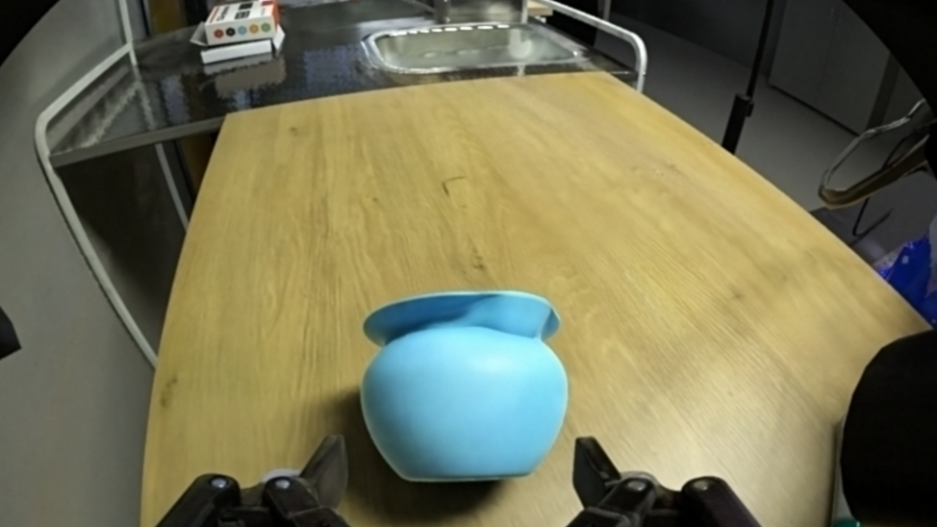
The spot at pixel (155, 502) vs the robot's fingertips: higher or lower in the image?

In the image, the spot at pixel (155, 502) appears lower than the robot's fingertips.

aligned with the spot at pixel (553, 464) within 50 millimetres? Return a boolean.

False

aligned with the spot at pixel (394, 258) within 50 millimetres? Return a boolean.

False

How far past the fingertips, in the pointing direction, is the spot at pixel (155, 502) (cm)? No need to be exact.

That'd be 2 centimetres.

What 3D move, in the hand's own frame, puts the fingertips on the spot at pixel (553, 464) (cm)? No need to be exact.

It's 5 centimetres to the right, 4 centimetres down and 6 centimetres forward in the gripper's frame.

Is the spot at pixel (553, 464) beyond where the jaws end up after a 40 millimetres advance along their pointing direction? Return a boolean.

True

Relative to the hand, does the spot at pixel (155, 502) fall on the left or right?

Left for the spot at pixel (155, 502).

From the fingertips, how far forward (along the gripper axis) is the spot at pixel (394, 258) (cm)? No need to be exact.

I'd say 20 centimetres.

